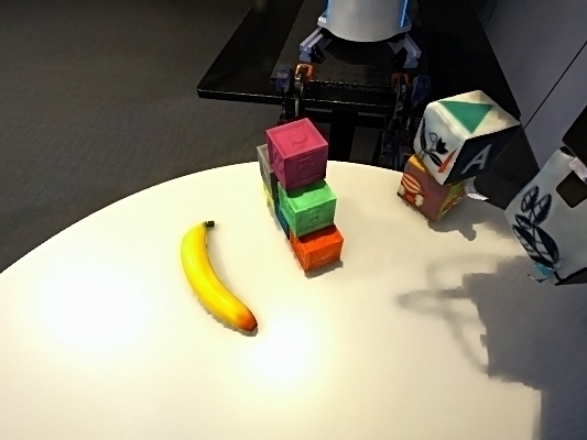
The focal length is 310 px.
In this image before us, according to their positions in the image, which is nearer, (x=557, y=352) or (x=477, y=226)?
(x=557, y=352)

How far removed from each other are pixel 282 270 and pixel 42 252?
1.183 feet

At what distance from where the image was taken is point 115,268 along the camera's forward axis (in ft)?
1.414

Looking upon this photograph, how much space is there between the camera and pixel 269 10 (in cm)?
84.6

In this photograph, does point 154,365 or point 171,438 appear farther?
point 154,365

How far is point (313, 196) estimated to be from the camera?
36.8 cm

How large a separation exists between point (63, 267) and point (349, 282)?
407mm

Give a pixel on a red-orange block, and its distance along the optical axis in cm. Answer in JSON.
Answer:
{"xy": [321, 245], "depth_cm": 38.7}

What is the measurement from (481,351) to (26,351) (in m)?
0.544

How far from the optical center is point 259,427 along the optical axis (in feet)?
1.054

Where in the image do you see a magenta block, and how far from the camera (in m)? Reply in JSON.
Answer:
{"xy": [306, 158], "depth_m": 0.343}

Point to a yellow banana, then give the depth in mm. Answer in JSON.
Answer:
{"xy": [199, 257], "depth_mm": 399}

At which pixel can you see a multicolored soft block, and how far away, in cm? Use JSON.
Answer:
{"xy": [437, 201], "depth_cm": 43.9}

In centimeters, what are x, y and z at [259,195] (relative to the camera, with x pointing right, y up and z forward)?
(-5.7, 4.1, 50.7)

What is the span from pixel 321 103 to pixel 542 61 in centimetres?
174.2

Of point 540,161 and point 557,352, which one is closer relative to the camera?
point 557,352

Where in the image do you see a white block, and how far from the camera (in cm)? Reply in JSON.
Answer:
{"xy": [475, 145], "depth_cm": 35.7}

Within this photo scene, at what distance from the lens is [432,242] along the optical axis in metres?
0.450

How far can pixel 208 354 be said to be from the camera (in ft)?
1.191

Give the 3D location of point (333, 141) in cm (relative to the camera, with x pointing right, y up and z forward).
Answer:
(10.1, 20.2, 79.2)

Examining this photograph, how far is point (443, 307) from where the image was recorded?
1.293 ft

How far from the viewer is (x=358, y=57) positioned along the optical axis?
2.125ft

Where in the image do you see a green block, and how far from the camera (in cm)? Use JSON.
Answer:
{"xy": [302, 215], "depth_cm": 36.5}
